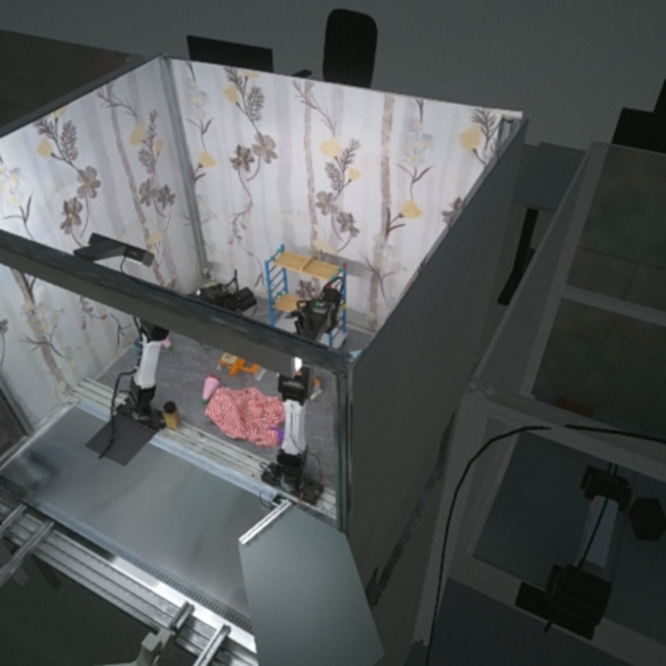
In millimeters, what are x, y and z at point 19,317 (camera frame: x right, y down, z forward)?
(-1007, -48, 1967)

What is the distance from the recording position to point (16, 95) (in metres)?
2.66

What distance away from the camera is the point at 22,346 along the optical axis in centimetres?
201.4

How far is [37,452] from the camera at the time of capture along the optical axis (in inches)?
81.33

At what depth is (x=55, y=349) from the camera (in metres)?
2.15

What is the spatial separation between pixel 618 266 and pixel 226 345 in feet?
4.11

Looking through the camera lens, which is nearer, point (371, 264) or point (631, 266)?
point (631, 266)

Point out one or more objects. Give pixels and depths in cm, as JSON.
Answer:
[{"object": "shelf", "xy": [304, 265], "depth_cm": 218.4}]

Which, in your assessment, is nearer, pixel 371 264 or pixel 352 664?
pixel 352 664

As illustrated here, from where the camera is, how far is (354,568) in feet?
4.57

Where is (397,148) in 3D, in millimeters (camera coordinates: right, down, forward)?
(205, -583, 1995)

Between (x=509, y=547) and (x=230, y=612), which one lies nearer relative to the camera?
(x=230, y=612)

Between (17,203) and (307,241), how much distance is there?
40.55 inches

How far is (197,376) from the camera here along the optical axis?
232.9 cm

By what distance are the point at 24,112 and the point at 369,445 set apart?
233.0 cm

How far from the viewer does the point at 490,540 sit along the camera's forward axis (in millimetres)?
1842

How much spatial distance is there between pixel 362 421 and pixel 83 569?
3.582 feet

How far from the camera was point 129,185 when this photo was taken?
2.23 meters
